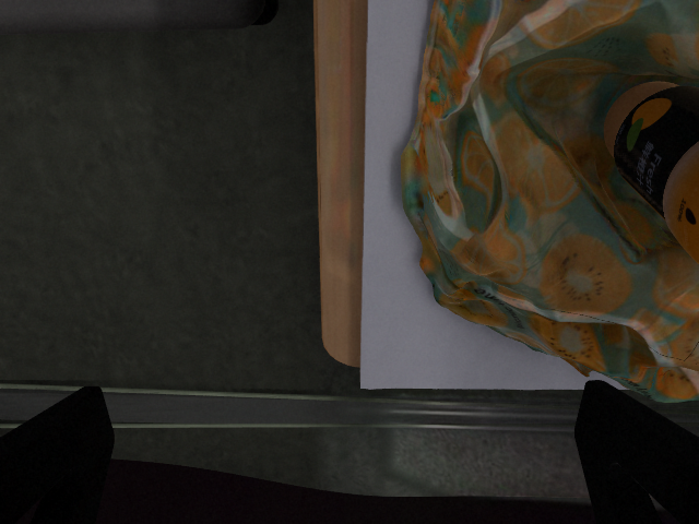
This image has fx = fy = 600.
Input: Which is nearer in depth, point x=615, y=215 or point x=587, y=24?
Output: point x=587, y=24
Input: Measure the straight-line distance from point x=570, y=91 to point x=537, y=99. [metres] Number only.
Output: 0.018
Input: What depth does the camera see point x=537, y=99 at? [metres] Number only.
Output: 0.319
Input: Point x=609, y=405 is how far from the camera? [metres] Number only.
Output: 0.101
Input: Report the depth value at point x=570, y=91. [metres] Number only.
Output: 0.319
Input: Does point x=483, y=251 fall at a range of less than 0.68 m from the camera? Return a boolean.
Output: true
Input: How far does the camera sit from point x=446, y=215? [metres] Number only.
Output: 0.318
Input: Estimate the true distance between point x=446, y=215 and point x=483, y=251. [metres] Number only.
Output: 0.027
